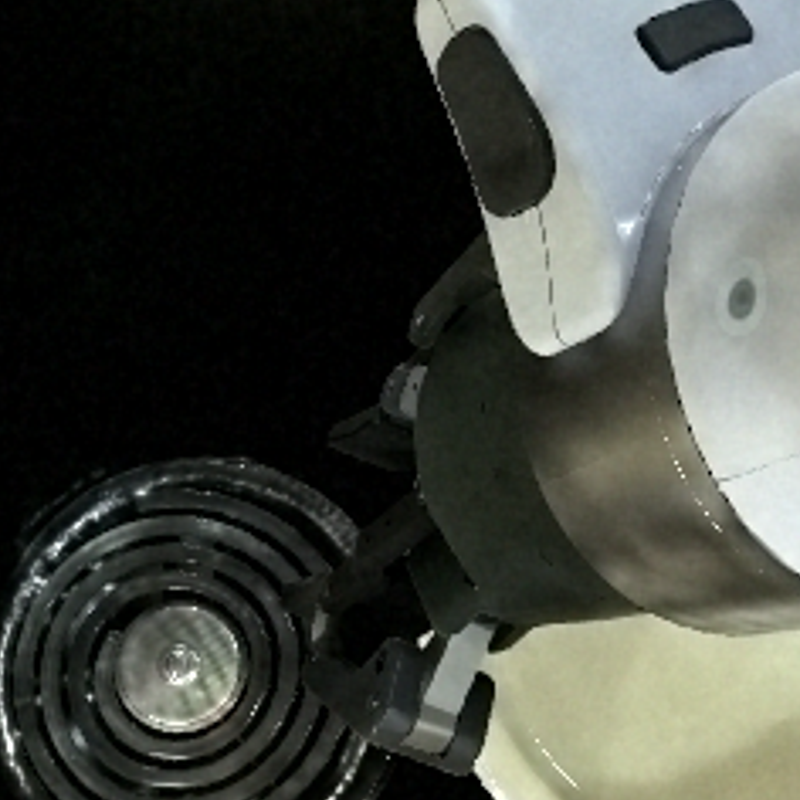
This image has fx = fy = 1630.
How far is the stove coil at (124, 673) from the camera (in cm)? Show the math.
Physical span ≈ 12.2 cm
Endpoints: (14, 685), (298, 655)
Span in the image = √((298 - 14)² + (685 - 655)²) = 286 px
Depth = focal length · physical span / span in the image = 1630 · 12.2 / 286 = 69.5 cm
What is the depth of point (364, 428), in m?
0.440
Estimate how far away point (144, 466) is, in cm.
70.6
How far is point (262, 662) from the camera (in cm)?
67.4
